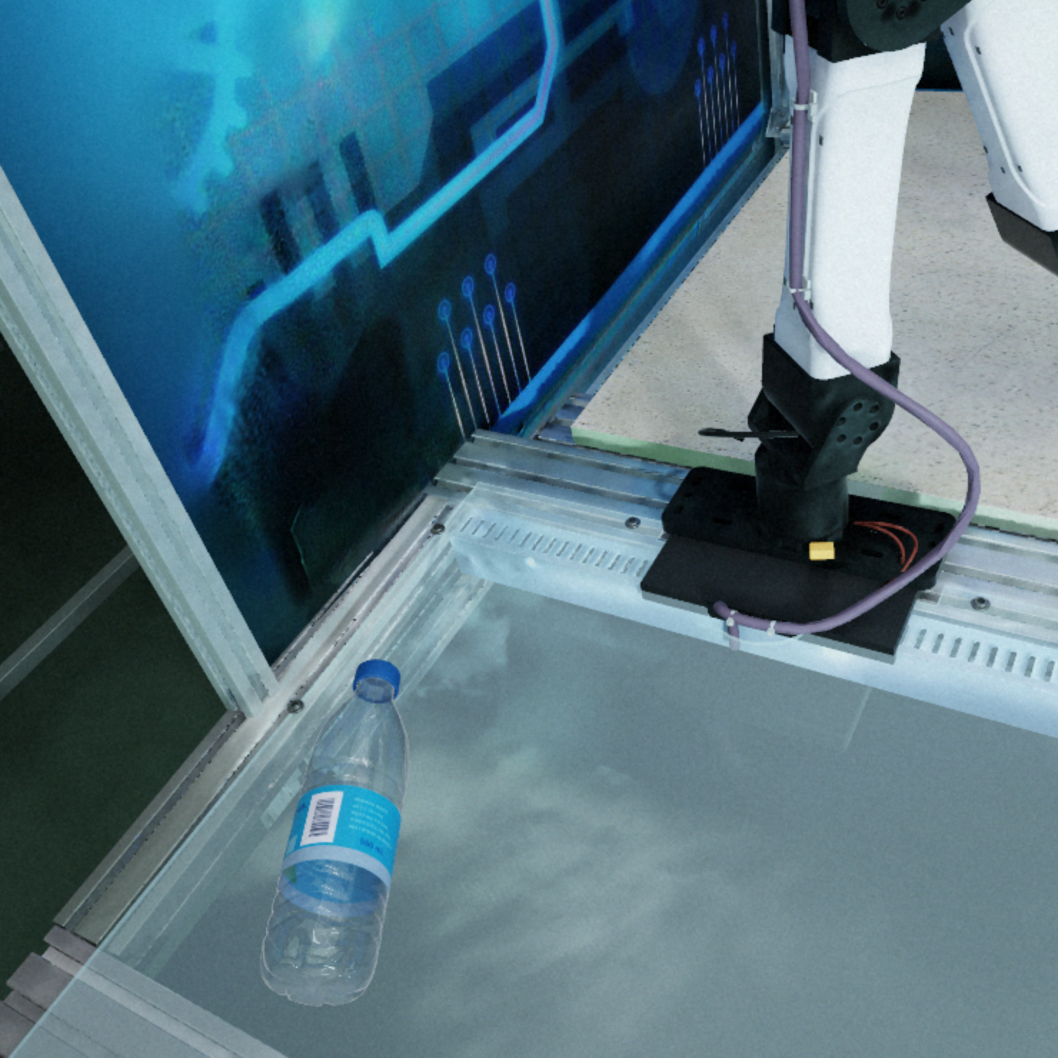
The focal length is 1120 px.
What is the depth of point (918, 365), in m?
0.941
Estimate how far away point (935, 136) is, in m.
1.242
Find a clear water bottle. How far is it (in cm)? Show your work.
Pixel: (323, 838)
Endpoints: (307, 1004), (386, 680)
Size in pixels = sqrt((386 - 307)^2 + (1004 - 680)^2) = 333 px
True size: about 20.1 cm
Depth = focal length * true size / size in pixels = 1120 * 20.1 / 333 = 67.6 cm
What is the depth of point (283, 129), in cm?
71.3
